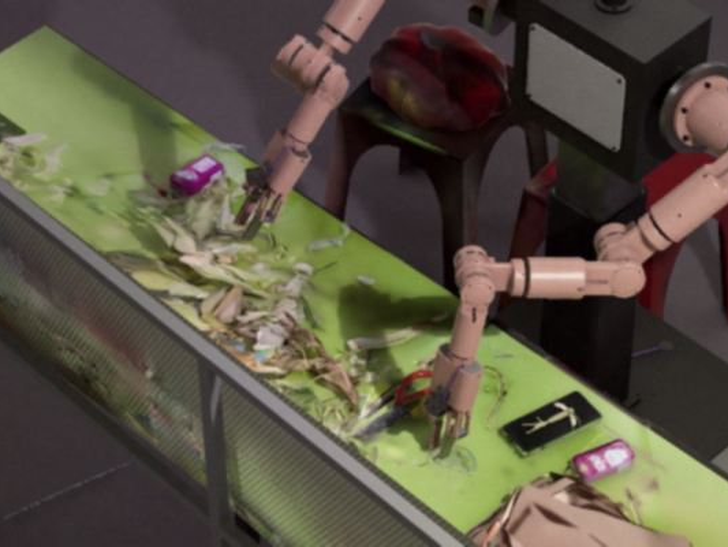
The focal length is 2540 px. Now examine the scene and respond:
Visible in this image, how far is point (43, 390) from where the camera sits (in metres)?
5.569

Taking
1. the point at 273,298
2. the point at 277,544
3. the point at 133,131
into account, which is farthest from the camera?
the point at 133,131

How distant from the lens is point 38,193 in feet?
15.752

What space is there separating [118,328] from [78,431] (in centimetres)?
130.0

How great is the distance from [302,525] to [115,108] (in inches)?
47.42

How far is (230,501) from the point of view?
427.2cm

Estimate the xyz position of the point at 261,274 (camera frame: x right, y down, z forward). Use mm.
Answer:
(-187, 1, 4630)

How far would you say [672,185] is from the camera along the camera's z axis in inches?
210.75

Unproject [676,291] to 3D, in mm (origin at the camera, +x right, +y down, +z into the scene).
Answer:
(712, 42, 5769)

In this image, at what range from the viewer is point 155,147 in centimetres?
489.2

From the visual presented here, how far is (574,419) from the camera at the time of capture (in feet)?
14.260

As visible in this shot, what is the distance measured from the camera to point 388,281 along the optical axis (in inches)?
182.19

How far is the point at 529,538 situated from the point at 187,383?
0.612 metres

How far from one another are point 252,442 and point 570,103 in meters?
0.874

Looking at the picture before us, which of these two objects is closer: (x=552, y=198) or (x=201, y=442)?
(x=201, y=442)

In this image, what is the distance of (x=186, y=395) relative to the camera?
13.666ft

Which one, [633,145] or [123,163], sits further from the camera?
[123,163]
